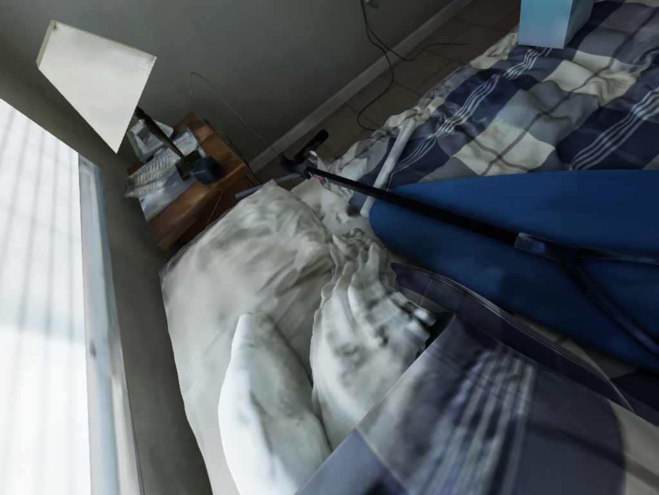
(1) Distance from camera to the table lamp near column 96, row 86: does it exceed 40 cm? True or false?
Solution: true
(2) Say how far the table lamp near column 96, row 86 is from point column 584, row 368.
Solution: The distance from the table lamp near column 96, row 86 to point column 584, row 368 is 120.6 cm.
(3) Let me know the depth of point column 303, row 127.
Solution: Point column 303, row 127 lies at roughly 208.9 cm from the camera.
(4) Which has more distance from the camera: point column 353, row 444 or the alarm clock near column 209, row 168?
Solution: Of the alarm clock near column 209, row 168 and point column 353, row 444, the camera is farther from the alarm clock near column 209, row 168.
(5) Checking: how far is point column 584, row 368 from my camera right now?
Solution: The camera sees point column 584, row 368 at a depth of 39.7 cm.
